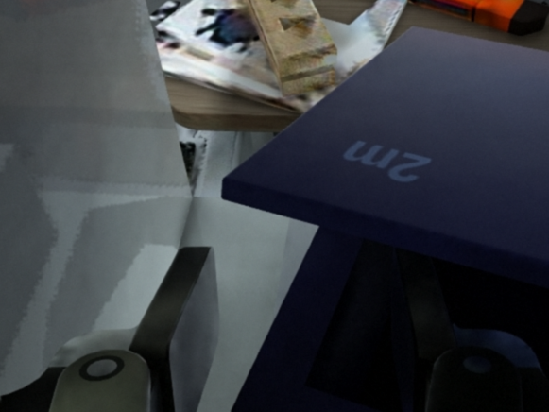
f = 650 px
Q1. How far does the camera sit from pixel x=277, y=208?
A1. Pixel x=277, y=208 sits about 9 cm away.

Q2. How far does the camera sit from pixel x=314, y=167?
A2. Pixel x=314, y=167 sits about 10 cm away.

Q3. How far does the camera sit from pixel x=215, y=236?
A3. Pixel x=215, y=236 sits about 38 cm away.

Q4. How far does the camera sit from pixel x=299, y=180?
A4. Pixel x=299, y=180 sits about 9 cm away.

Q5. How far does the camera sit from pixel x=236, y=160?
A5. Pixel x=236, y=160 sits about 104 cm away.

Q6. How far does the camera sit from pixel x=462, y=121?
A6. Pixel x=462, y=121 sits about 12 cm away.

